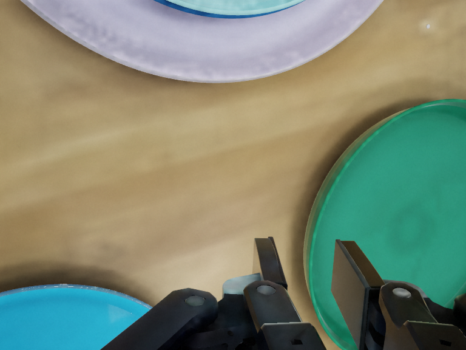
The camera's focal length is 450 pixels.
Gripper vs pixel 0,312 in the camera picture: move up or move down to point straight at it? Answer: down
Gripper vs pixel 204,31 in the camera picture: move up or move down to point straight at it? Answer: up
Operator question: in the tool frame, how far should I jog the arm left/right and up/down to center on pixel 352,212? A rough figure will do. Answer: right: 6 centimeters, then down: 2 centimeters
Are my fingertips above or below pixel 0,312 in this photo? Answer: above
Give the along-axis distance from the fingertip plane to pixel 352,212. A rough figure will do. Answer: 12 centimeters
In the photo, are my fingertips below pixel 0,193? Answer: yes
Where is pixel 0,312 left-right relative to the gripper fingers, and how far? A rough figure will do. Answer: left: 14 centimeters
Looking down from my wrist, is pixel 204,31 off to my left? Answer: yes
